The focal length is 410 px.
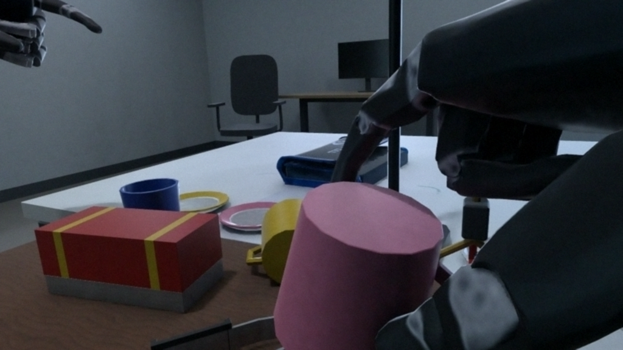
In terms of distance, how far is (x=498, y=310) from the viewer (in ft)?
0.321

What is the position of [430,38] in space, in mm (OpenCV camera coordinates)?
(38, -43, 129)

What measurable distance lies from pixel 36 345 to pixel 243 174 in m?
0.495

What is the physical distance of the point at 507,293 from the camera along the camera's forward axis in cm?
9.7

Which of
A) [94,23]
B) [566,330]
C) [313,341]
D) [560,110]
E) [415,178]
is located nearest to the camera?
[566,330]

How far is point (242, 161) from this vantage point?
872 millimetres

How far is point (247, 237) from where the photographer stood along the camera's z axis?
1.497 ft

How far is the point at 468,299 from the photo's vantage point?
107mm

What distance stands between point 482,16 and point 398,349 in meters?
0.103

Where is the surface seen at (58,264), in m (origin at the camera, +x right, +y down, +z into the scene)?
(-0.209, 0.074, 0.337)

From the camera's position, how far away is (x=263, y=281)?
356 millimetres

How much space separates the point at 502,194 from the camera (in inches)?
5.23

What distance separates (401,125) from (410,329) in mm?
73

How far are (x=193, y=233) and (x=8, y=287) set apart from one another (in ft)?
0.627

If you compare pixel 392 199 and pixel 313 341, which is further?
pixel 392 199

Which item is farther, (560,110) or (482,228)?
(482,228)

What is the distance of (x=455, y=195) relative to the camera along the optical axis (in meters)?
0.579

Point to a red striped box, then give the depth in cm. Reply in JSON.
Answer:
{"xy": [127, 238], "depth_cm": 30.9}
